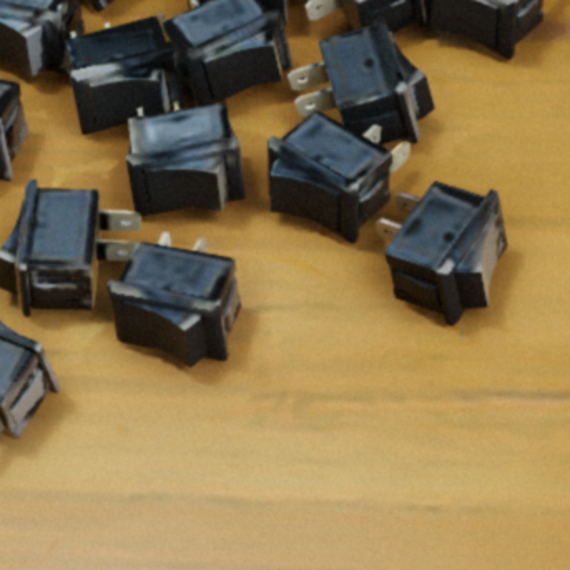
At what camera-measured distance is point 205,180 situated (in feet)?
1.305

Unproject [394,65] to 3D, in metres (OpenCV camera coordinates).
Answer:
(0.021, -0.041, 0.405)

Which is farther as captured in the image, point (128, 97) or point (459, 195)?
point (128, 97)

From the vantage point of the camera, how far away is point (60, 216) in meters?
0.393

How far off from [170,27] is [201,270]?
0.060 meters

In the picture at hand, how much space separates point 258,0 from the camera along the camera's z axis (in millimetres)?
421

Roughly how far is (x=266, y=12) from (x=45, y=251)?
0.219ft

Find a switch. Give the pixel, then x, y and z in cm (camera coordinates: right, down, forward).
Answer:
(393, 83), at (2.0, -3.8, 40.4)

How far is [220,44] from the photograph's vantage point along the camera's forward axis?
41.3 centimetres

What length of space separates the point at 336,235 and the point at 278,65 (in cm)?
3.9

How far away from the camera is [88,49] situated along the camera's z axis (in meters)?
0.418

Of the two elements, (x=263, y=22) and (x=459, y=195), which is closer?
(x=459, y=195)

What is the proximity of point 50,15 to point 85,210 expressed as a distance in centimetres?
4.8

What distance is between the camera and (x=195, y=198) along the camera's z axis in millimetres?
402

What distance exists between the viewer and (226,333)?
0.387 meters

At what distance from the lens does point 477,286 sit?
0.379m

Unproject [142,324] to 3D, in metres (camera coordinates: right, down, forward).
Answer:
(-0.025, 0.007, 0.383)
